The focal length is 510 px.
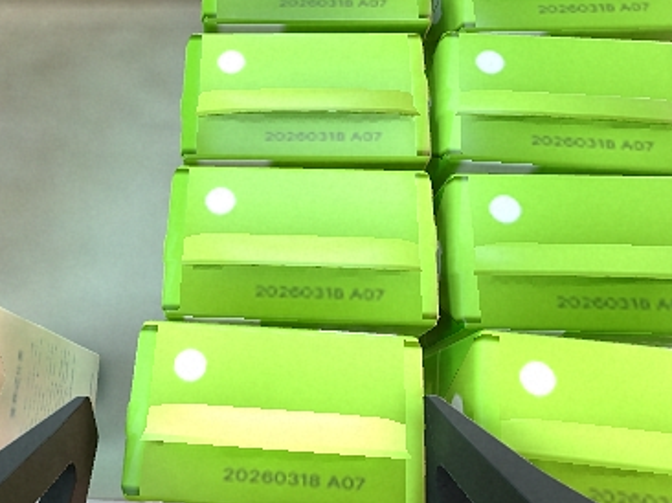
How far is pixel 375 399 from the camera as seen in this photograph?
0.363 ft

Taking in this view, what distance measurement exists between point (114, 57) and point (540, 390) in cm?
25.0

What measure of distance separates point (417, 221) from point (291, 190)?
31mm

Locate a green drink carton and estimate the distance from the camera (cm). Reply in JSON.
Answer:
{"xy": [202, 397], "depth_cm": 10.5}

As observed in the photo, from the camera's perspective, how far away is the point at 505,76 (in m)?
0.149

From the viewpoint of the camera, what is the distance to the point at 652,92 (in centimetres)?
15.3

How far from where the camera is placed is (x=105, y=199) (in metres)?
0.230

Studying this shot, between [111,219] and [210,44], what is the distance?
0.119 meters

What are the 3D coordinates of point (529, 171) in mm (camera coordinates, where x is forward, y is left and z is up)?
(143, -47, 19)

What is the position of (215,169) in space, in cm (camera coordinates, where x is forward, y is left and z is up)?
(12.5, 3.0, 2.0)

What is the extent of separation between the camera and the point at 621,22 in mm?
161

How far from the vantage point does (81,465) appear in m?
0.097

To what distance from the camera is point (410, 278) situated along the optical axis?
0.402ft

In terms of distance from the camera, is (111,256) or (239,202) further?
(111,256)

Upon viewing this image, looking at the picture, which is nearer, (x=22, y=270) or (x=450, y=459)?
(x=450, y=459)

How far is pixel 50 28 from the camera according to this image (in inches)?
10.21

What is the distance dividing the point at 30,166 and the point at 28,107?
3.4 centimetres

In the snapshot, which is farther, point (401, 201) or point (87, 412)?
point (401, 201)
